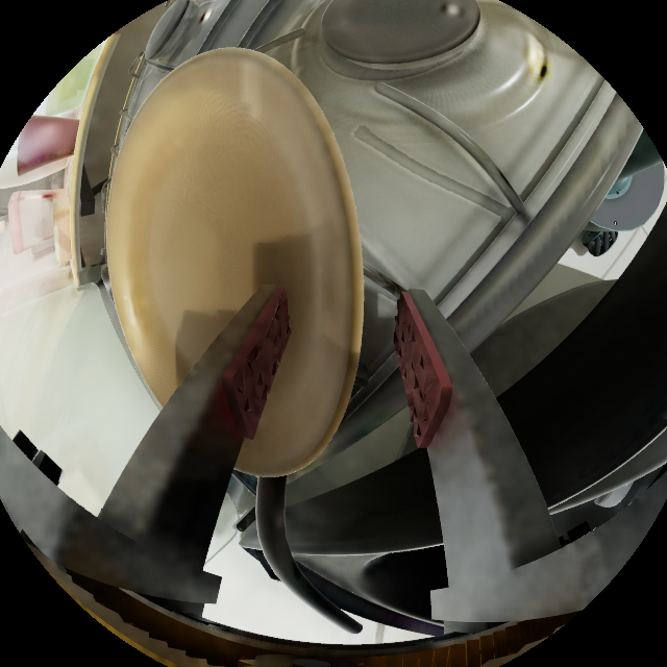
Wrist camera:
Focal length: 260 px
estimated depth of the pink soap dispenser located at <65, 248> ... 26 centimeters
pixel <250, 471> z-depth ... 13 centimeters
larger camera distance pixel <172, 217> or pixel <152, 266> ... pixel <152, 266>
